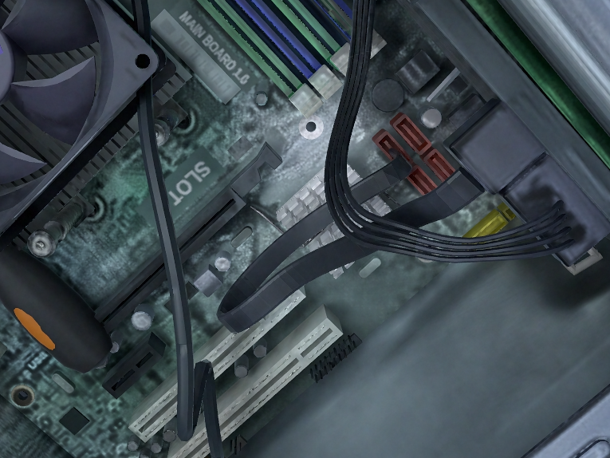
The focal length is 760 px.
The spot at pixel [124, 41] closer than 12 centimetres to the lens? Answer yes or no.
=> No.
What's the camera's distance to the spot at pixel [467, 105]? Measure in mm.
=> 274 millimetres.
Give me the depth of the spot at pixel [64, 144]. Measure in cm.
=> 23.3 centimetres.
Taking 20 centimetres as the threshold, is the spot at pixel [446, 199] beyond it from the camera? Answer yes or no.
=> No.
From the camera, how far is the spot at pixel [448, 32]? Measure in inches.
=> 6.0 inches.
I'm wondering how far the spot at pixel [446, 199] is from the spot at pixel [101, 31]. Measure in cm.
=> 10.2 centimetres.
